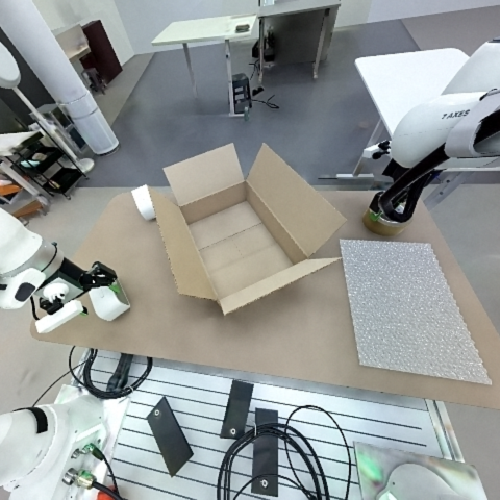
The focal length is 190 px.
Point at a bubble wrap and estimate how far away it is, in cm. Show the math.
Pixel: (413, 327)
Endpoints: (353, 322), (456, 304)
Size in the image = √((456 − 353)² + (322 − 304)²) = 105 px
True size ≈ 24.9 cm
Distance = focal length × true size / size in the image = 190 × 24.9 / 105 = 45.1 cm
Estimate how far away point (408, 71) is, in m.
1.162
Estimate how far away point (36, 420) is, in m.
0.392
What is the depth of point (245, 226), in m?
0.667
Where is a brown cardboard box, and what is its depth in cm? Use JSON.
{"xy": [249, 256], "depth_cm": 60.3}
